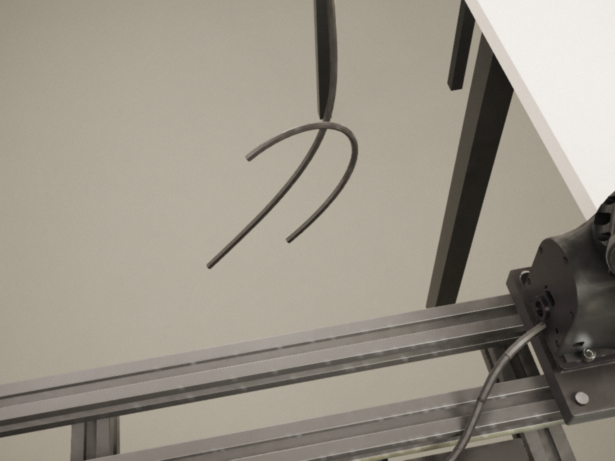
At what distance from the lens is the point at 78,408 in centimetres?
50.9

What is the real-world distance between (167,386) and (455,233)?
69.6 cm

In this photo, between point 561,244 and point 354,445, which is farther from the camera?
point 354,445

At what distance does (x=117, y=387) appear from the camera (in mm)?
514

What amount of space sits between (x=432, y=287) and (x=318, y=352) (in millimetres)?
804

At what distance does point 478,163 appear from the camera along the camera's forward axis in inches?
38.15

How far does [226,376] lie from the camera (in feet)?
1.691

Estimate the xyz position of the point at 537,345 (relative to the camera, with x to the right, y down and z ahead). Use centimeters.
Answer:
(17.2, 8.6, 50.8)

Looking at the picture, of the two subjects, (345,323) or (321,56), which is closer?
(345,323)

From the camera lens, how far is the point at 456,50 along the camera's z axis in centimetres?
165.1

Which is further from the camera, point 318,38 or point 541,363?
point 318,38

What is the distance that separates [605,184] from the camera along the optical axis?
59.9 centimetres

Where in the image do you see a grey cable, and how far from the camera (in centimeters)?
(493,376), 47.3 centimeters

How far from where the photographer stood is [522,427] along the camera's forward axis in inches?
19.73

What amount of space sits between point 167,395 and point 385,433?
0.167m

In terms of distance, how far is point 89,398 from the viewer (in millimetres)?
510

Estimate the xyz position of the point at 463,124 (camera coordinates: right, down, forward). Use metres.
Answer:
(0.220, -0.149, 0.952)

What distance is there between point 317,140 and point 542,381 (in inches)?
14.61
